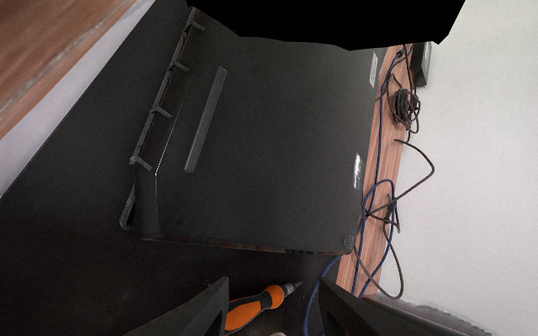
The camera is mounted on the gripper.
Report the distance the dark cable @ 429,175 lies ahead of the fingertips along the gripper's heading. Measure in centimetres. Reply in plain English.
24.1 centimetres from the fingertips.
Determine the displacement, expressed in the gripper frame, that brings the fingertips to the spot at pixel 365,81. Measure in centimetres. Reply in plain English.
The move is 12.7 centimetres right, 15.3 centimetres up and 19.9 centimetres forward.
How far is the spot at pixel 302,263 from my fingertips (centimetres)? Reply in plain English.
Approximately 13.6 centimetres.
What distance lies between the spot at pixel 96,54 and the tips of the gripper (centimetres)? Reply in plain English.
15.5 centimetres away.
Where do I need to move, side to side and up and down, to be pointing at the dark cable @ 429,175 (centimetres)? Reply in plain English.
The move is 25.8 centimetres right and 1.6 centimetres up.
